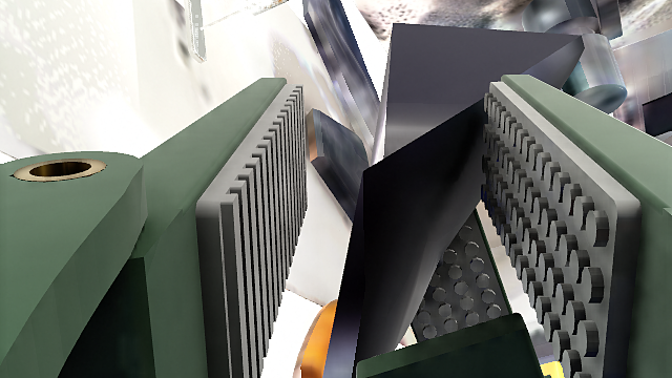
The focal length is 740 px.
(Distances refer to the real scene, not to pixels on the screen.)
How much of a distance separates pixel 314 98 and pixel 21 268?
36.3 cm

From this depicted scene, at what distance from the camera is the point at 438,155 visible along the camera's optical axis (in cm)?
11.5

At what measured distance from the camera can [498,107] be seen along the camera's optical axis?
10.9 cm

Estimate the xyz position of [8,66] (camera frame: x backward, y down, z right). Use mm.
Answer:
(-173, -29, -76)

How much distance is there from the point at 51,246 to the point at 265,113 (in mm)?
64

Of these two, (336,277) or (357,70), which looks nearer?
(336,277)

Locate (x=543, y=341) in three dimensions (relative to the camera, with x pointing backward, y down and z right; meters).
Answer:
(-0.671, 0.138, 0.188)

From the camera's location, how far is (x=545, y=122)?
0.090 meters

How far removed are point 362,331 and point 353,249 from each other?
1.6cm

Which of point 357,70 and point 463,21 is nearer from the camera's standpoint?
point 463,21

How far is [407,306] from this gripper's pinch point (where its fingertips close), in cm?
3.0

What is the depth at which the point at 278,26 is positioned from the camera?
37.6 centimetres

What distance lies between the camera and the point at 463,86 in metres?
0.134

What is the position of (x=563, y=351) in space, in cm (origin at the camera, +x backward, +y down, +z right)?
(-7.3, 1.6, 2.2)

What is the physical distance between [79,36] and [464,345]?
153 mm

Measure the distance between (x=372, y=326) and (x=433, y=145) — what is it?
3.0cm

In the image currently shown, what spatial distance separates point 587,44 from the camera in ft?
0.752

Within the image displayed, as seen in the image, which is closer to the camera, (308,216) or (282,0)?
(282,0)

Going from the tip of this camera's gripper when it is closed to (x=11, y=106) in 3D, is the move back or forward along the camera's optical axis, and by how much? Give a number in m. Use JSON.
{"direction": "forward", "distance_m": 0.044}

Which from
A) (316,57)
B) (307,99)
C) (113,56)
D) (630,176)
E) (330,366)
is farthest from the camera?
(316,57)

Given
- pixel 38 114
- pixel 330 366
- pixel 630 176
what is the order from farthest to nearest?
pixel 38 114 → pixel 330 366 → pixel 630 176

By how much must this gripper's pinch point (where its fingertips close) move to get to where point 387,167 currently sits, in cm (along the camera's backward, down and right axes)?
(2.2, 0.4, -0.2)

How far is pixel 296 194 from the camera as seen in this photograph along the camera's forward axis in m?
0.112

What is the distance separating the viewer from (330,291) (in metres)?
0.320

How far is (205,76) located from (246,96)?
0.563ft

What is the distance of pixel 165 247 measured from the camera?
5.2cm

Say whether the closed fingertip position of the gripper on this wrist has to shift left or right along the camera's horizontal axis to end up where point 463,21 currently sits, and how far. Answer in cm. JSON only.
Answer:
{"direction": "right", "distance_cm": 3.4}
